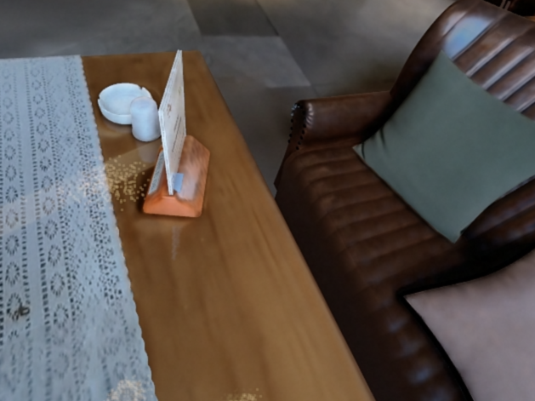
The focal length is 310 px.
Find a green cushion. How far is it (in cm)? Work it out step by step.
Location: (447, 136)
Endpoints: (410, 92), (514, 187)
Apparent size = √((514 − 410)² + (187 − 92)²) = 141 px
Physical size ≈ 38.9 cm
Distance = focal length × physical size / apparent size = 310 × 38.9 / 141 = 85.5 cm
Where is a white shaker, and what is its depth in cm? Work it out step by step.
Location: (145, 131)
Endpoints: (143, 96), (147, 141)
Apparent size = √((147 − 143)² + (141 − 96)²) = 45 px
Physical size ≈ 7.7 cm
Distance = focal length × physical size / apparent size = 310 × 7.7 / 45 = 53.0 cm
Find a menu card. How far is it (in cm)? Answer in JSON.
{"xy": [175, 191], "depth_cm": 44.3}
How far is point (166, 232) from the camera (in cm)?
45.1
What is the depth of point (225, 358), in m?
0.372
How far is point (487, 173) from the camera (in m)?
0.847
